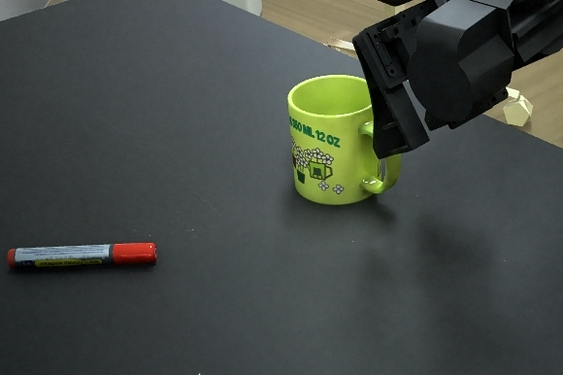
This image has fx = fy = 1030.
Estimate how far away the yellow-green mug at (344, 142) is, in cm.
99.8
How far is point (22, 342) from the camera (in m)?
0.819
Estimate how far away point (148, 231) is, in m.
0.945
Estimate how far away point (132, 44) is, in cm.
130.7
